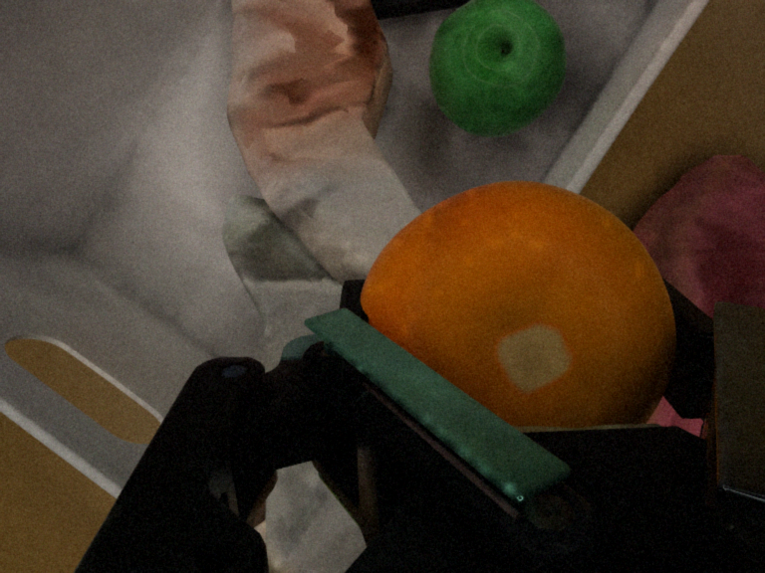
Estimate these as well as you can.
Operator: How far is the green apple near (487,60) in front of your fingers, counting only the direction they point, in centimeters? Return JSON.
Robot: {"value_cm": 17.9}
